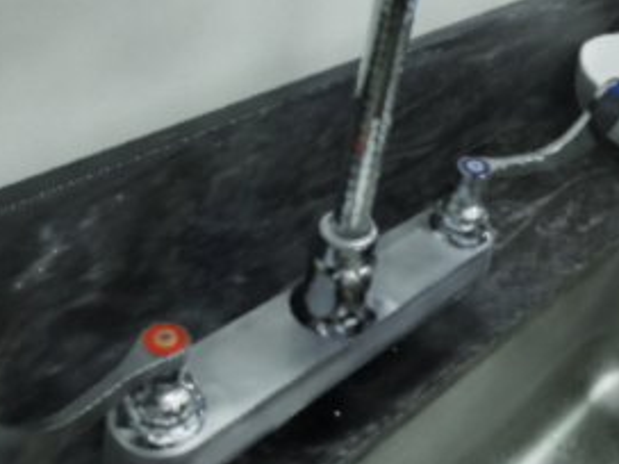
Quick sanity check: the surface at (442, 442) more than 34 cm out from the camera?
yep
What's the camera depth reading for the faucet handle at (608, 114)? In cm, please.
48.0 cm
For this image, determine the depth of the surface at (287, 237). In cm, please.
48.8 cm
